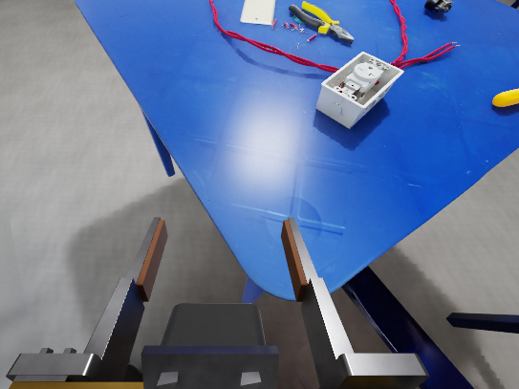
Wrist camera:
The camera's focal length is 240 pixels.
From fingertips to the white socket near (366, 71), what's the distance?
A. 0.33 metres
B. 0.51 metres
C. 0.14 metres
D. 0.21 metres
A
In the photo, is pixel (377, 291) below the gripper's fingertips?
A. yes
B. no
A
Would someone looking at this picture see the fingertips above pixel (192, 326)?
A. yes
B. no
A
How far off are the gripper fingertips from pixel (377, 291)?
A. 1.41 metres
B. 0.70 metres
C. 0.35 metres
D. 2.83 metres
C
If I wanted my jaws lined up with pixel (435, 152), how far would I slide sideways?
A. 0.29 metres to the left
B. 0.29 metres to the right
B
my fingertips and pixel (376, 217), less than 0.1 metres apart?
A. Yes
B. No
B
